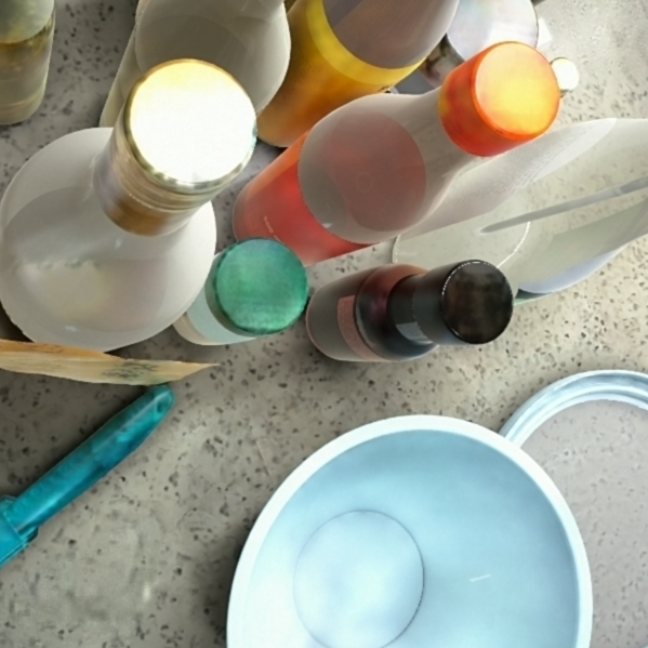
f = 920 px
How far does the white bottle at 93,274 lie from the point of view of this shot?
(A) 29.0 centimetres (B) 8.9 centimetres (C) 16.1 centimetres (D) 52.1 centimetres
A
How far does the surface at 498,571 lie from the point of view of this shot?
(A) 25.8 centimetres (B) 49.7 centimetres
B
How far does the surface at 437,51 lie from the point of view of this shot?
(A) 39.7 centimetres (B) 23.4 centimetres
A
